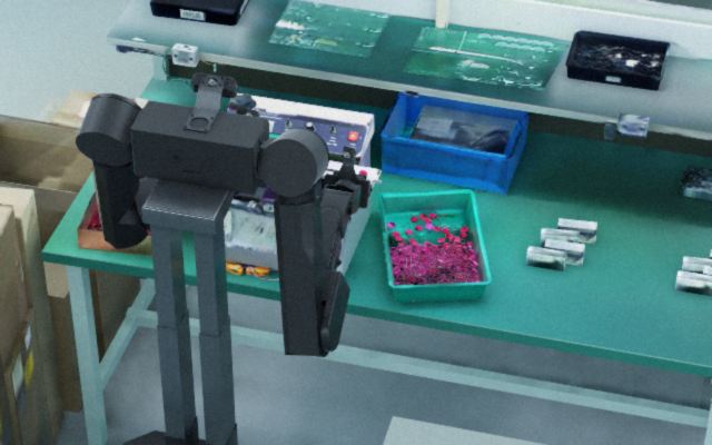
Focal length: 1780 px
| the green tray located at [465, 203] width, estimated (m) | 0.24 |
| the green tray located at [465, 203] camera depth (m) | 4.43 |
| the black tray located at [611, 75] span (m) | 0.24 |
